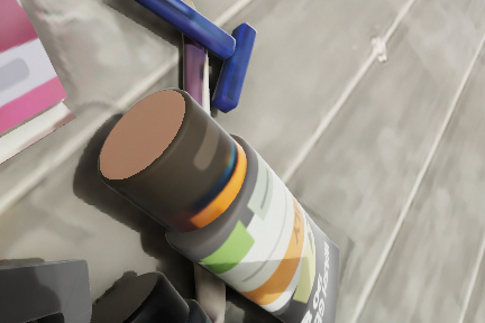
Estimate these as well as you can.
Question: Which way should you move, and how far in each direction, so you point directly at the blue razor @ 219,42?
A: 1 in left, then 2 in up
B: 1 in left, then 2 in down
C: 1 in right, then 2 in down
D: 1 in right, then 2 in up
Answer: A

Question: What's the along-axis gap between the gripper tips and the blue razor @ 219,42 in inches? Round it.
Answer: 4 in

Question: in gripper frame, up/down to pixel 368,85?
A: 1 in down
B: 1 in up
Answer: B

